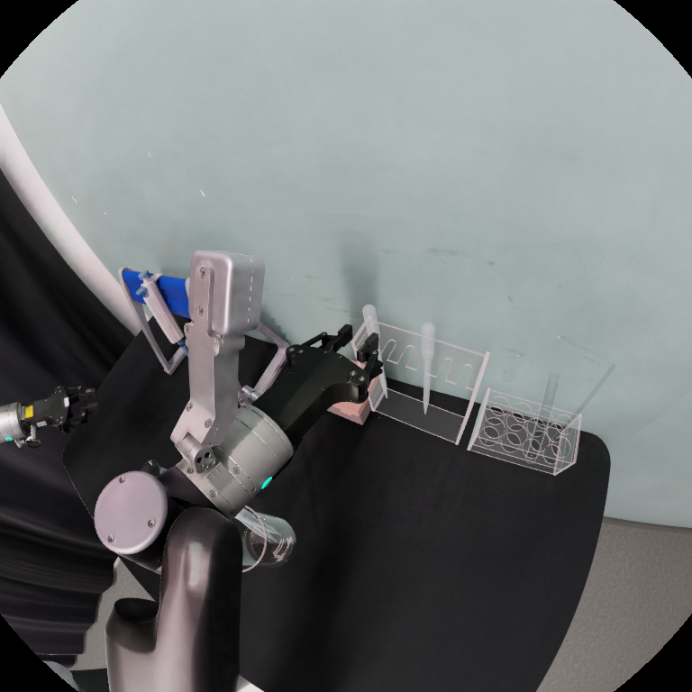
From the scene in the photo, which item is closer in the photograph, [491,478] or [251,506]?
[491,478]

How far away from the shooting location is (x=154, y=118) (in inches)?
9.74

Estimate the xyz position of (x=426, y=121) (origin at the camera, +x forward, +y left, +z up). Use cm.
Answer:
(17.4, -6.0, 16.6)

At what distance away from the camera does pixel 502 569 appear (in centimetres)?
29.9

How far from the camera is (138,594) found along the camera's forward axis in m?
0.880

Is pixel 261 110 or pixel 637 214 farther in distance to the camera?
pixel 261 110

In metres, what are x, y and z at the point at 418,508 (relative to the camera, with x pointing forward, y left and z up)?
(0.387, -0.106, -0.237)

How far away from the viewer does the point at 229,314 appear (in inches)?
5.52

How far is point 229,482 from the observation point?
17.3 cm

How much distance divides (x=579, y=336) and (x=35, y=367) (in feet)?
4.341

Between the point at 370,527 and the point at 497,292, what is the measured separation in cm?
35.7

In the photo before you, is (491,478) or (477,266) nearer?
(477,266)

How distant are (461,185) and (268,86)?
0.617 feet

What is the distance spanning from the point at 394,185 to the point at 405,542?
0.440m

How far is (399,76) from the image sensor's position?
15.1 cm

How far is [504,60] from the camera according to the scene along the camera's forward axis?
0.362 feet

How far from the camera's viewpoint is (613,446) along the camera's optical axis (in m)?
0.373
